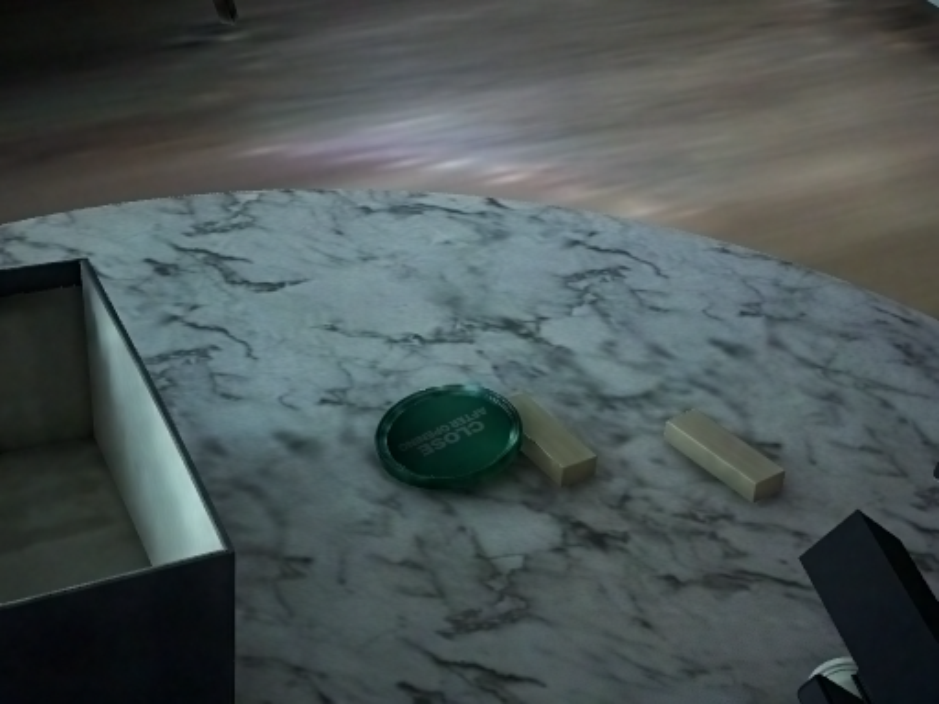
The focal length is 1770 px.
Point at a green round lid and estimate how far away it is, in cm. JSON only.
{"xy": [481, 413], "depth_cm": 104.3}
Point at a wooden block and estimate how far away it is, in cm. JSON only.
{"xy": [740, 468], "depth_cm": 101.4}
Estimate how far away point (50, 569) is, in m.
0.923
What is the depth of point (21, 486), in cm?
98.0
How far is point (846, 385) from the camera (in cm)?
112.1
